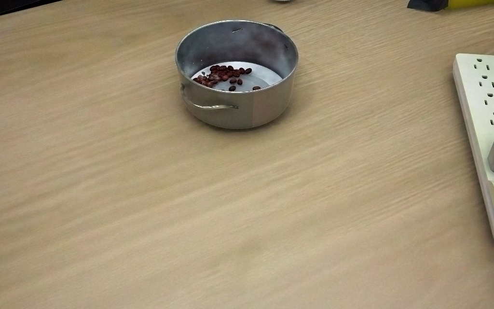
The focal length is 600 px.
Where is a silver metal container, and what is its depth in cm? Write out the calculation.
Location: (267, 103)
Opposite edges: (178, 74), (295, 74)
Apparent size = 295 - 178 = 117 px
Real size ≈ 11.0 cm
Distance = focal length · real size / apparent size = 600 · 11.0 / 117 = 56.4 cm
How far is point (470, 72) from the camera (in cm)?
61.9
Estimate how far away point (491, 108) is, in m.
0.578
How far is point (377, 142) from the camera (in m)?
0.582
